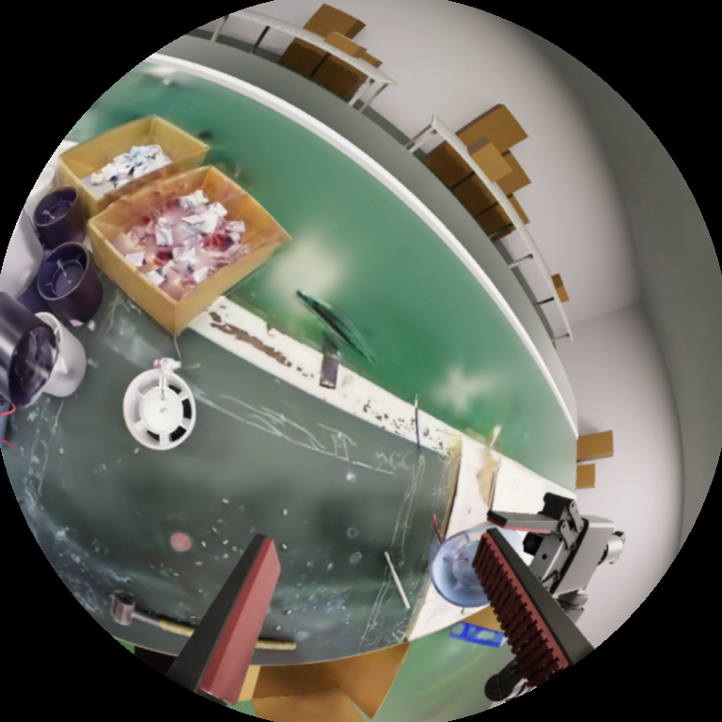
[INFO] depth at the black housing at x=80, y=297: 110 millimeters
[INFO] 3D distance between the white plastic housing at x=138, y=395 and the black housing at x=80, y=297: 102 millimeters
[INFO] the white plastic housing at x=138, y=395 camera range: 136 millimeters
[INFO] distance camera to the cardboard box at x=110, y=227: 133 millimeters
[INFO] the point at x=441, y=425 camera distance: 396 millimeters
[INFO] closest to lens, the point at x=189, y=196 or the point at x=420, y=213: the point at x=189, y=196
